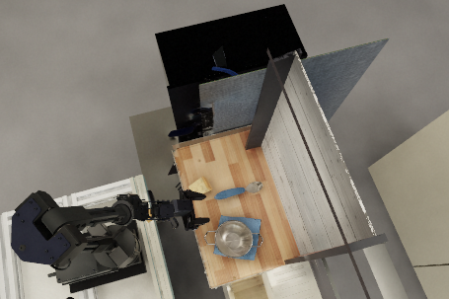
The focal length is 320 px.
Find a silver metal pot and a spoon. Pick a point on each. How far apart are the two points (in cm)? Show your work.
Silver metal pot: at (232, 236), depth ≈ 82.5 cm
Spoon: at (257, 186), depth ≈ 86.8 cm
Offset in the image plane ≈ 14.8 cm
Depth offset = 86.8 - 82.5 = 4.3 cm
Straight-line distance = √(offset in the image plane² + depth offset²) = √(14.8² + 4.3²) = 15.4 cm
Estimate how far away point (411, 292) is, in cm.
127.3
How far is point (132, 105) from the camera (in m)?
1.526
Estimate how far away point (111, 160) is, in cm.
144.2
